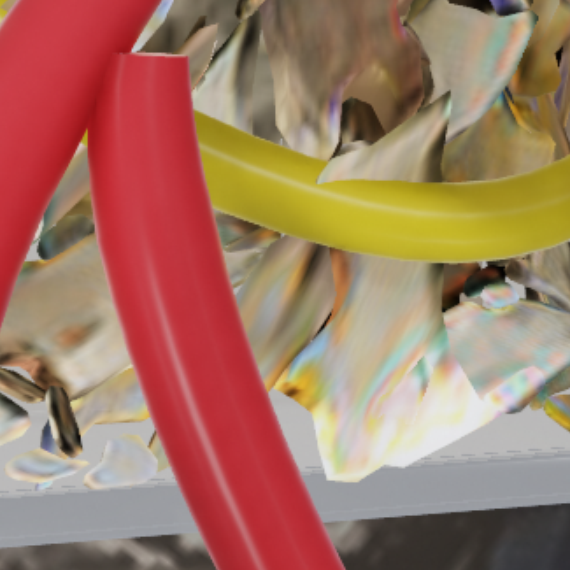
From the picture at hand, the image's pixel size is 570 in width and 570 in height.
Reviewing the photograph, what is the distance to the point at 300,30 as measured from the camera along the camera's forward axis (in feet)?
0.67

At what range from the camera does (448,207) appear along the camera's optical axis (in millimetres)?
195

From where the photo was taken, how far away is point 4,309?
11.5 cm

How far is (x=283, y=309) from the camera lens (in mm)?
210

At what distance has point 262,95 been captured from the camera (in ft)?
0.71

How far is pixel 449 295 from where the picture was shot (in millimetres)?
248

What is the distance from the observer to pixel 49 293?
21.7cm

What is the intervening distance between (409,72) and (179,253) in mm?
102

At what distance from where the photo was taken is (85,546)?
26.8 centimetres

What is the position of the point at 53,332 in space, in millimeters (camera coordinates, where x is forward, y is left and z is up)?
(217, 32, -6)

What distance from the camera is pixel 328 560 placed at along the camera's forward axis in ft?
0.39

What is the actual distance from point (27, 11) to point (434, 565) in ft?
0.59

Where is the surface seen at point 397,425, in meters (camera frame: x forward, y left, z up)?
(0.230, -0.016, -0.020)

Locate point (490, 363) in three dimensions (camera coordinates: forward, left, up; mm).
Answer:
(236, -30, -12)
